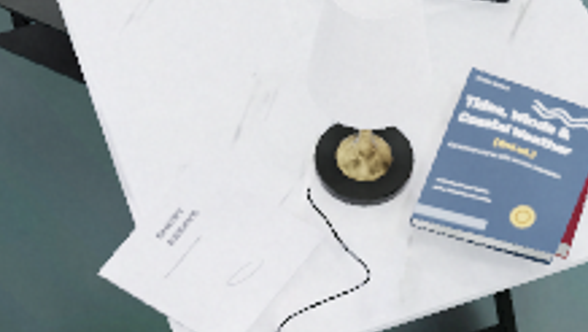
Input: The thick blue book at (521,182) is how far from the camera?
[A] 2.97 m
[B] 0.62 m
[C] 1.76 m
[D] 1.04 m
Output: [C] 1.76 m
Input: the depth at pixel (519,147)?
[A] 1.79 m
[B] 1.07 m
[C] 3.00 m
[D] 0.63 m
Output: [A] 1.79 m
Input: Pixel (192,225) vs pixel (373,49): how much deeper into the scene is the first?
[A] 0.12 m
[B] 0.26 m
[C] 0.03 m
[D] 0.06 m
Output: [B] 0.26 m
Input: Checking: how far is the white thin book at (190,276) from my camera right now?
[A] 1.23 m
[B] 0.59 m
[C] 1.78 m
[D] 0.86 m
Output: [C] 1.78 m
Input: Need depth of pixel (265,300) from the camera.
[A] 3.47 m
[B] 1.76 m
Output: [B] 1.76 m
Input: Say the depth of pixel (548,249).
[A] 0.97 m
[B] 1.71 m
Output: [B] 1.71 m
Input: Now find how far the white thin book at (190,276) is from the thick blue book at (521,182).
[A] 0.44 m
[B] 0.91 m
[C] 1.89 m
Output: [A] 0.44 m
